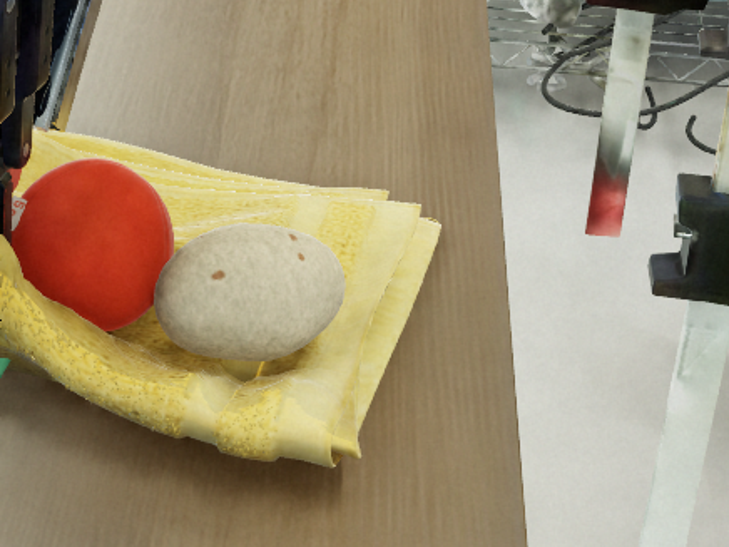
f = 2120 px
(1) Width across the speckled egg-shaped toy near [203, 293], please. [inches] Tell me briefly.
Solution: Looks like 2.2in.
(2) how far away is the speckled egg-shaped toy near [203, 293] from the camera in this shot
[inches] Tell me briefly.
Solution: The speckled egg-shaped toy near [203, 293] sits about 24.7in away.
